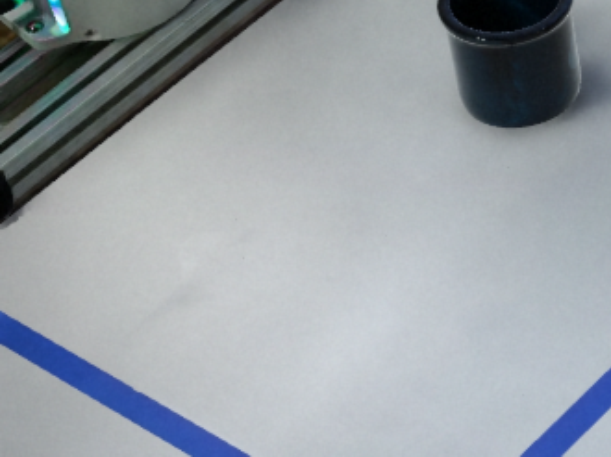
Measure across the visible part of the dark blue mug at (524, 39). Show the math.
Actual size ≈ 9.7 cm
Endpoints: (451, 58), (573, 27)
Apparent size = √((573 - 451)² + (58 - 27)²) = 126 px
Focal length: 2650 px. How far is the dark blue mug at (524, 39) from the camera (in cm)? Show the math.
Depth = focal length · actual size / apparent size = 2650 · 9.7 / 126 = 204.0 cm
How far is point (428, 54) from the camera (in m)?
2.131
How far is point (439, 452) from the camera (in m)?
1.801
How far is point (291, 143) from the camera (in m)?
2.070
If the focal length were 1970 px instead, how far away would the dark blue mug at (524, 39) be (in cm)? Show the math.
Depth = focal length · actual size / apparent size = 1970 · 9.7 / 126 = 151.7 cm
